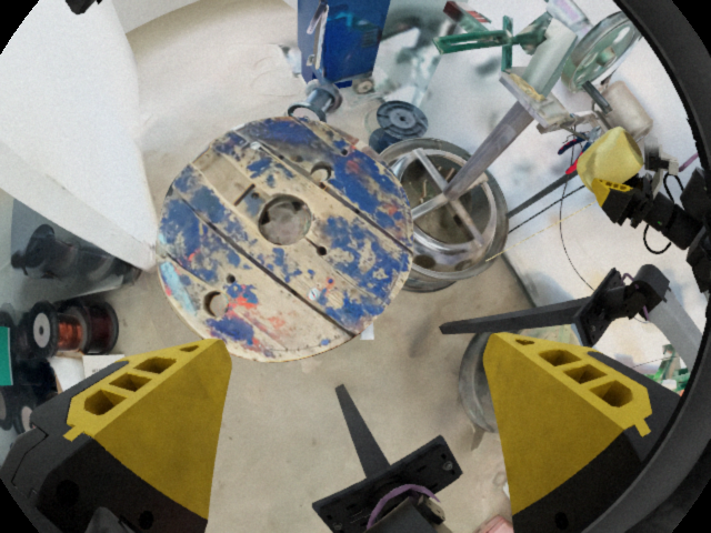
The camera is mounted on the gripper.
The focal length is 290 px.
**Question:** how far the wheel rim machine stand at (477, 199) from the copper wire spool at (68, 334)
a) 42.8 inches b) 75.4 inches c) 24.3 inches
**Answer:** b) 75.4 inches

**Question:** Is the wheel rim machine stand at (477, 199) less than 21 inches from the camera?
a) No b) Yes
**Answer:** a) No

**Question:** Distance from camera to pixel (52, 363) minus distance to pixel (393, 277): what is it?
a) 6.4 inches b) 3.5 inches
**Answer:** a) 6.4 inches

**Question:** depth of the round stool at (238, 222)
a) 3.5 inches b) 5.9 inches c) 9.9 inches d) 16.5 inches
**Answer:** d) 16.5 inches

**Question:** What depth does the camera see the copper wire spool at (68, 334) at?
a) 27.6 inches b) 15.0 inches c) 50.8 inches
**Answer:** a) 27.6 inches

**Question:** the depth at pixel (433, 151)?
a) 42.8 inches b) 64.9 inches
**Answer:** a) 42.8 inches

